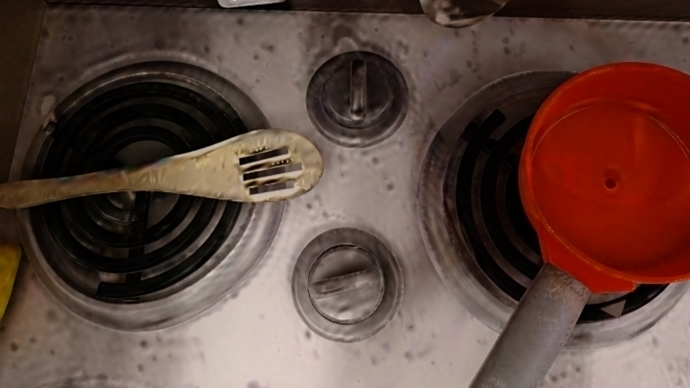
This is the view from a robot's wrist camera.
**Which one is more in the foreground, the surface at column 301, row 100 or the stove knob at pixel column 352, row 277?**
The stove knob at pixel column 352, row 277.

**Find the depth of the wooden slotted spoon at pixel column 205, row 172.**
232 millimetres.

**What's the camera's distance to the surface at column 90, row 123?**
259 millimetres.

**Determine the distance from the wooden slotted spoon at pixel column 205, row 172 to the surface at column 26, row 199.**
84 millimetres.

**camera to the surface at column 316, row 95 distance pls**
255 millimetres.

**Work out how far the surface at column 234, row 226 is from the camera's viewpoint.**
242 millimetres.

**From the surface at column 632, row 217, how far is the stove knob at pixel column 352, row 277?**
125 millimetres.

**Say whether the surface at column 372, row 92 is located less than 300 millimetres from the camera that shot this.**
Yes.

